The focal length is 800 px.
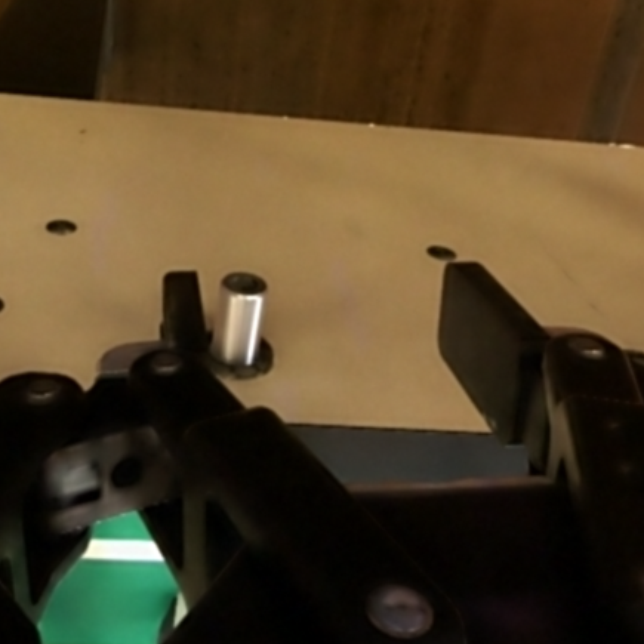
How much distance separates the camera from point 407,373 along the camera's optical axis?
283mm

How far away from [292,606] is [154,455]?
45 mm

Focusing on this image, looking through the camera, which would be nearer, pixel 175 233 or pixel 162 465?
pixel 162 465

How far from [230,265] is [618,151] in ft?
1.07

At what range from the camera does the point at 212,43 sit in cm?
100.3

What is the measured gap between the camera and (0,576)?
0.320ft

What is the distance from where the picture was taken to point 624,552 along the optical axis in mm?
87

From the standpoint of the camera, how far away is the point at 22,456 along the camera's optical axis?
0.327ft

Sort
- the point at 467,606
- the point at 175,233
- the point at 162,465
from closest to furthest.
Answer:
1. the point at 467,606
2. the point at 162,465
3. the point at 175,233

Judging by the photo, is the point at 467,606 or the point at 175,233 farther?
the point at 175,233

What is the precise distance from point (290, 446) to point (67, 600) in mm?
389

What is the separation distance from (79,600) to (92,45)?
0.46 metres

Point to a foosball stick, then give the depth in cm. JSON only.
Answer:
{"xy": [245, 290], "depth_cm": 25.4}

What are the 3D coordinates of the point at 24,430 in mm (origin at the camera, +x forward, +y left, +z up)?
(104, 40, -14)

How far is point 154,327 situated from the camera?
0.28 meters

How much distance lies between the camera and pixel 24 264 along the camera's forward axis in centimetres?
29.5

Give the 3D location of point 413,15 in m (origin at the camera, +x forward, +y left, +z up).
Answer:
(1.037, -0.117, 0.404)

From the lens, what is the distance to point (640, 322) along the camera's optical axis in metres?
0.35
